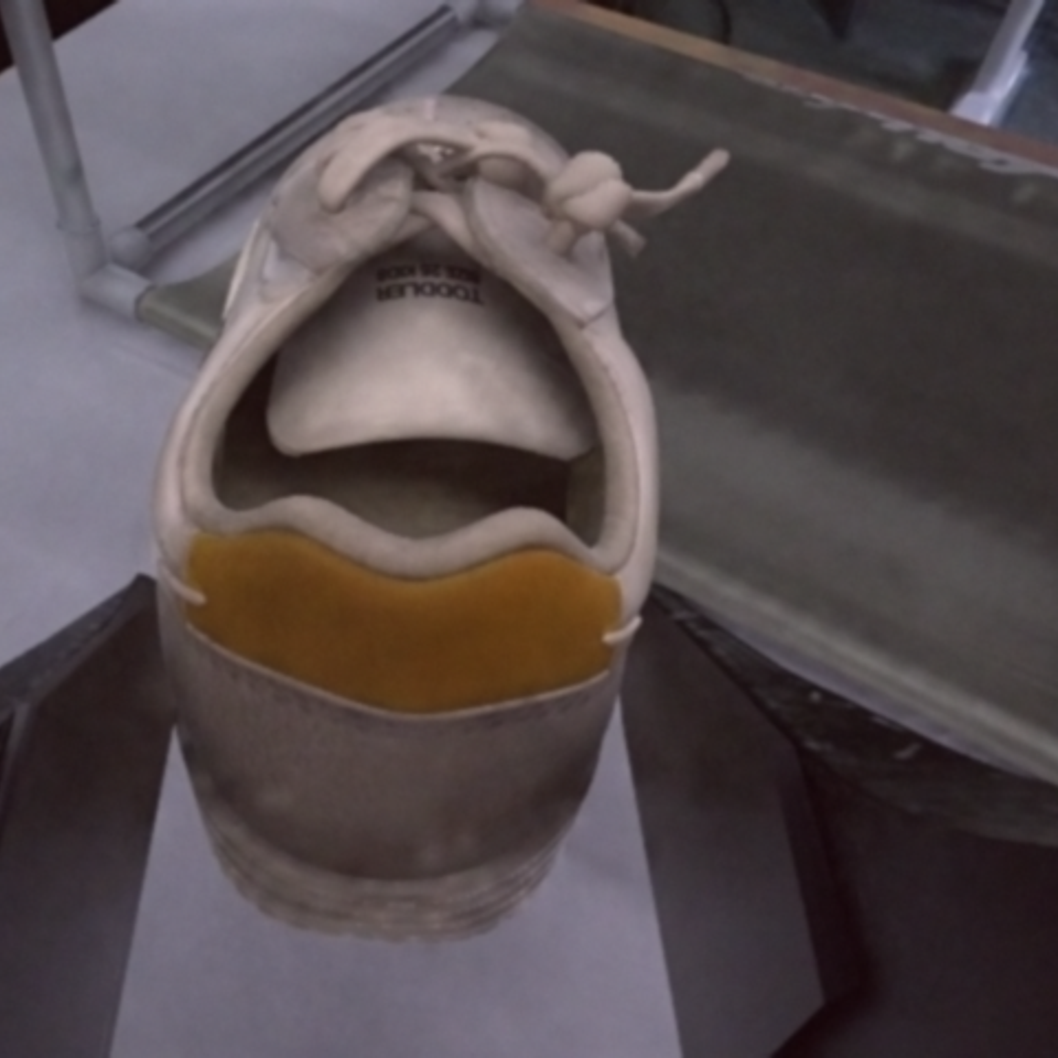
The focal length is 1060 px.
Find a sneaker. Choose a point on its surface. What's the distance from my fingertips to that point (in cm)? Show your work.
Where the fingertips would meet: pixel (395, 575), depth ~ 14.2 cm
Sneaker: pixel (468, 386), depth ~ 13.9 cm
Ahead = object depth - fingertip depth = 13.9 - 14.2 = -0.3 cm
Right of the fingertips ~ 1.0 cm
Down from the fingertips ~ -2.5 cm
Distance = sqrt(ahead**2 + right**2 + down**2) = sqrt((-0.3)**2 + 1.0**2 + (-2.5)**2) = 2.7 cm
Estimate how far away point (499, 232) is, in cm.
13.2
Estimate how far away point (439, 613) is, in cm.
9.9
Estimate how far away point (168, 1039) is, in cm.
23.0
